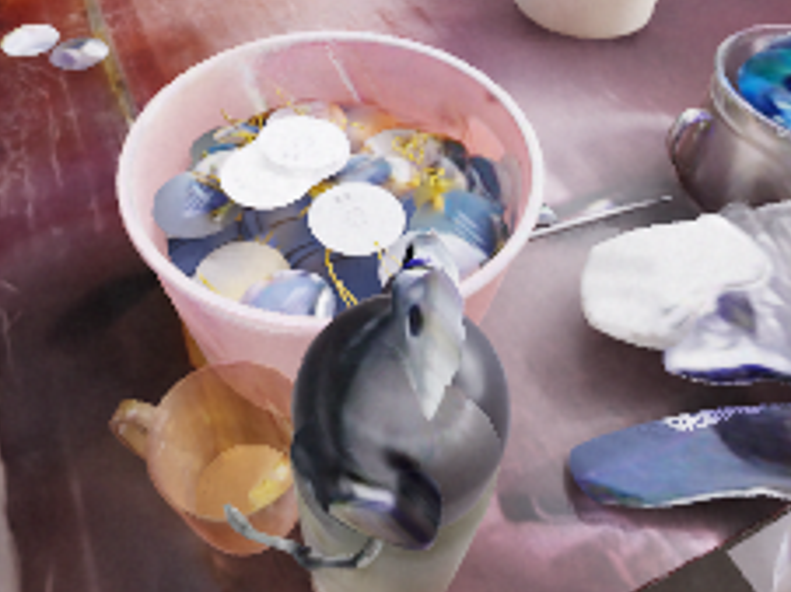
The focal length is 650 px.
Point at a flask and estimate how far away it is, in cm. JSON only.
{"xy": [376, 429], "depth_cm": 16.0}
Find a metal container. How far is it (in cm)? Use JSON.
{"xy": [733, 134], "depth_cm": 45.7}
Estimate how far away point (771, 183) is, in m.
0.45
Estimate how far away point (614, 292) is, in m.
0.40
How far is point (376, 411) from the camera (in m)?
0.16
